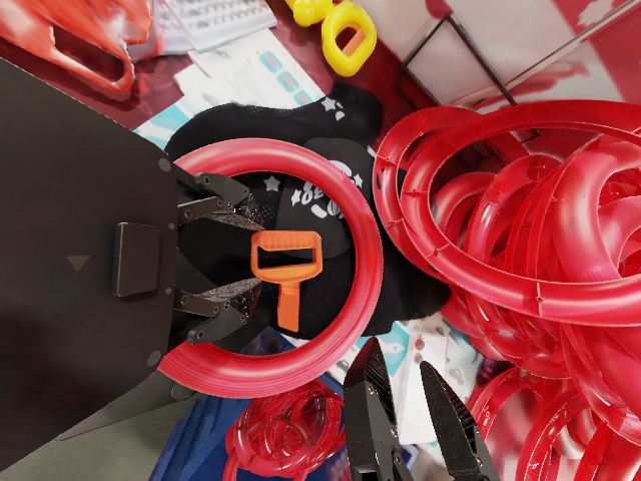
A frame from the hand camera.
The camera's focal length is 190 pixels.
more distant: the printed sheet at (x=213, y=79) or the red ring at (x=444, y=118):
The red ring.
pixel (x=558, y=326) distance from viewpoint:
11 inches.
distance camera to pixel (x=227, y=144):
8 inches.
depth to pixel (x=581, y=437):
15 inches.
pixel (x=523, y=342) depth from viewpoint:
12 inches.
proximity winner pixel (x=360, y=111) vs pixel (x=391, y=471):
Pixel (x=391, y=471).
